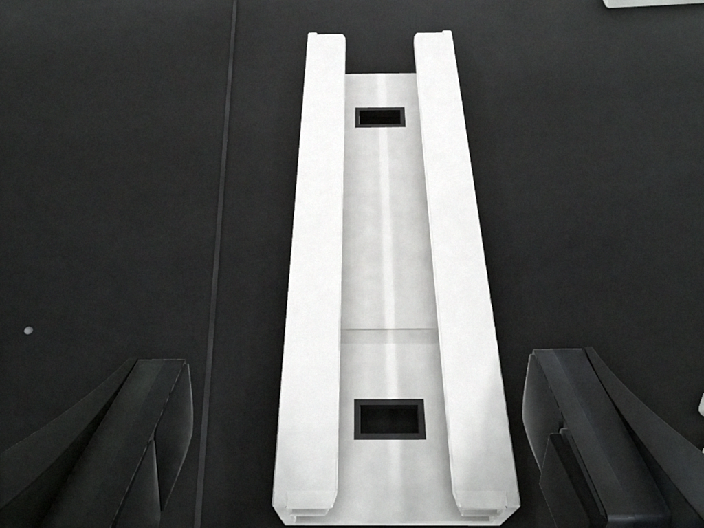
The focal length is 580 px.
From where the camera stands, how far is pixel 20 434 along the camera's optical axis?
14.2 cm

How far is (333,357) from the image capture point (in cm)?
12.9

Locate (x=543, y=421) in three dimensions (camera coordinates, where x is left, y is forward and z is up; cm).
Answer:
(-3.5, 10.6, -2.9)

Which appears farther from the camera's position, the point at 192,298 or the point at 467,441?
the point at 192,298

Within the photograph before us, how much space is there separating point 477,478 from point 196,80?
17.0 centimetres

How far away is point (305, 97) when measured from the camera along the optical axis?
0.177 m

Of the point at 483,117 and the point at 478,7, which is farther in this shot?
the point at 478,7

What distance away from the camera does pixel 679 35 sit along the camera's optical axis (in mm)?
222

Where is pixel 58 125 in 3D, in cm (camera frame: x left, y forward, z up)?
(10.2, 20.2, 4.8)

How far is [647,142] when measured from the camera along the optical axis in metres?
0.192

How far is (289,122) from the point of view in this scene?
0.201 metres

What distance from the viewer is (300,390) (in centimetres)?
12.5

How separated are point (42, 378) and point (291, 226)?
0.078 meters

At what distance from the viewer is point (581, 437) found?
9.7 centimetres

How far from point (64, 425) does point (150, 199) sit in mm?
102

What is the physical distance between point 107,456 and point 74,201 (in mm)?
117

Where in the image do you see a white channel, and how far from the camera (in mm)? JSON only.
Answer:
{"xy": [394, 318], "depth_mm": 153}

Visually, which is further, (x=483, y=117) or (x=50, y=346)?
(x=483, y=117)
